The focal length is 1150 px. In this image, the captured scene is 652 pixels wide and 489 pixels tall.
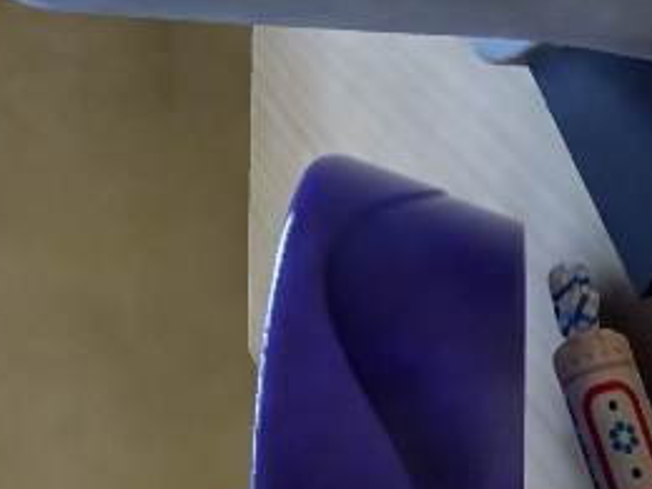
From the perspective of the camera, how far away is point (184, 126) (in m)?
0.681

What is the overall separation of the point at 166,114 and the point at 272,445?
0.539 m

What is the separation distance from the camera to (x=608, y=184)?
16.2 centimetres

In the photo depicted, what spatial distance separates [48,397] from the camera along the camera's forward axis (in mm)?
715

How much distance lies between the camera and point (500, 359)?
0.532 ft

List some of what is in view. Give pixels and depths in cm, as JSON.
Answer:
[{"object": "purple bowl", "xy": [359, 362], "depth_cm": 15.8}, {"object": "candy", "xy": [605, 397], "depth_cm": 19.6}]

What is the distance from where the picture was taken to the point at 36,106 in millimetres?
653

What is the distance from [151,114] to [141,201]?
5.3 cm

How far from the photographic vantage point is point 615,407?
19.5 centimetres

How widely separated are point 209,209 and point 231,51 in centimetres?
9.6

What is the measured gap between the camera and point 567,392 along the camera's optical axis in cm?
20.2

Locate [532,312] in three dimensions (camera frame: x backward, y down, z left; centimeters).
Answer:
(-24.3, 1.4, -4.4)

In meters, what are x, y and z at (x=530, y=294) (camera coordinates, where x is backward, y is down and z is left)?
(-0.243, 0.011, -0.044)

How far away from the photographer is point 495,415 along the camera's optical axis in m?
0.159
